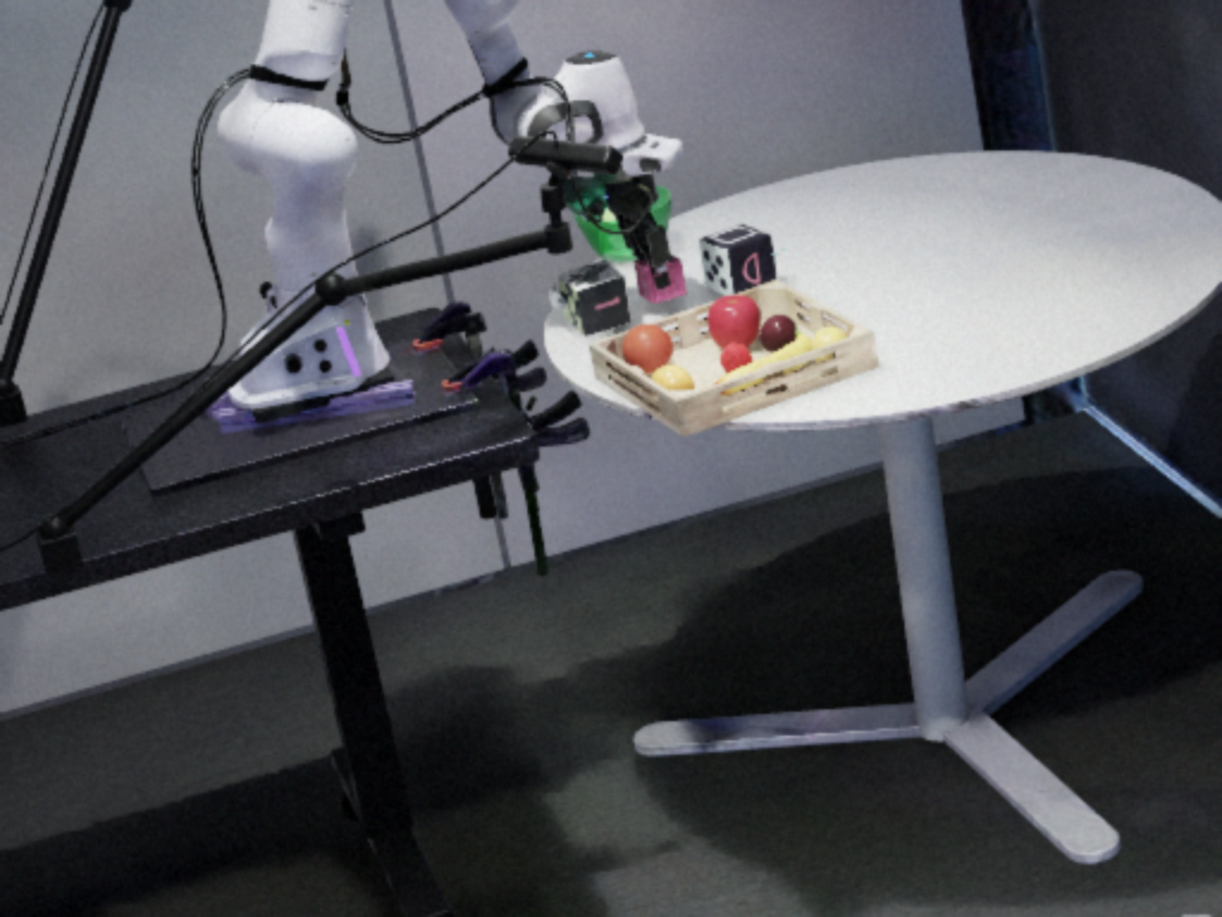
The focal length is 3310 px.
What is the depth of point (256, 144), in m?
4.414
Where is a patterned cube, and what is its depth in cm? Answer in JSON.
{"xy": [597, 292], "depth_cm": 472.4}
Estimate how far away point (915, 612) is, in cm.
492.9
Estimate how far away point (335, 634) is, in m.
4.675
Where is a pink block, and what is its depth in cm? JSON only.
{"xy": [674, 287], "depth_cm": 477.2}
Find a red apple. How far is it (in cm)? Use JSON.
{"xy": [731, 314], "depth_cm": 454.8}
